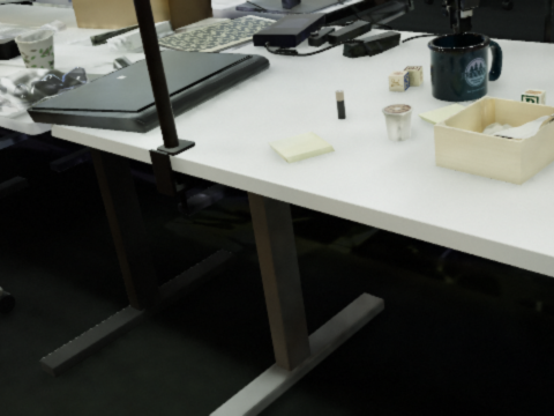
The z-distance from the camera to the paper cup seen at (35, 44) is 176 cm.
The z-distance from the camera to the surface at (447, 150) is 104 cm.
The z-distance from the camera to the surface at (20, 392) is 202 cm.
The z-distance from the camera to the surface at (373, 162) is 111 cm.
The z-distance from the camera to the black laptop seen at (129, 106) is 139 cm.
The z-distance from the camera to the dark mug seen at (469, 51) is 124 cm.
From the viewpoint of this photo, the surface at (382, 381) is 185 cm away.
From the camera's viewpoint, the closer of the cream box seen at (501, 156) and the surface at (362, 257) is the cream box seen at (501, 156).
